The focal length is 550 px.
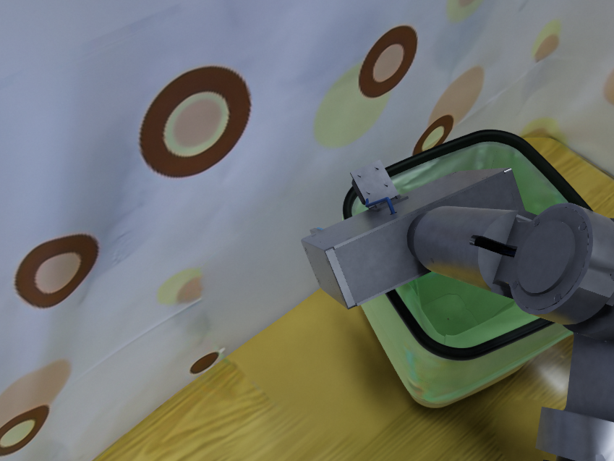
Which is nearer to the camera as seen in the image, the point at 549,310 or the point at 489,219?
the point at 549,310

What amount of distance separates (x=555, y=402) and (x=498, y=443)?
0.096 meters

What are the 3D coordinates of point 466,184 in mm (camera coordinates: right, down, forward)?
(112, -32, 382)

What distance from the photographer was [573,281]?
0.216 metres

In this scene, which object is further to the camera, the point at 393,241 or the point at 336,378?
the point at 336,378

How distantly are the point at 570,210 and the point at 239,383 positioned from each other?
1.992 feet

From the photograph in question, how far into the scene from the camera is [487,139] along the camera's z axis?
607mm

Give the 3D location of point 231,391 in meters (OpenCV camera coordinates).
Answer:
(-0.105, 0.223, 0.752)

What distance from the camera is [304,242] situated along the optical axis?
41.8 cm

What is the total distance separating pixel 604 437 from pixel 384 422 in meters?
0.530

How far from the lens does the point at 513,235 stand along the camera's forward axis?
0.266 m

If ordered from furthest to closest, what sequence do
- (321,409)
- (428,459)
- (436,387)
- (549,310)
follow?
1. (321,409)
2. (428,459)
3. (436,387)
4. (549,310)

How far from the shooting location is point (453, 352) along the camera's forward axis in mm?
476

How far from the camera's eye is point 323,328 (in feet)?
2.584

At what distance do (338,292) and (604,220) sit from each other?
0.596 ft

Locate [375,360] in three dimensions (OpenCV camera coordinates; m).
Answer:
(0.096, 0.181, 0.756)

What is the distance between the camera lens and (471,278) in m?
0.283

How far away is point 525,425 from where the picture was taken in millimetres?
691

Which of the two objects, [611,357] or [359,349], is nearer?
[611,357]

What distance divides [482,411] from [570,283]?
0.548 m

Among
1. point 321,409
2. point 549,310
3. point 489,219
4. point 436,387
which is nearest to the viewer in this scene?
point 549,310

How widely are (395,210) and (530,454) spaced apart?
461 millimetres

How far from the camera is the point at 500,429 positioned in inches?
27.20
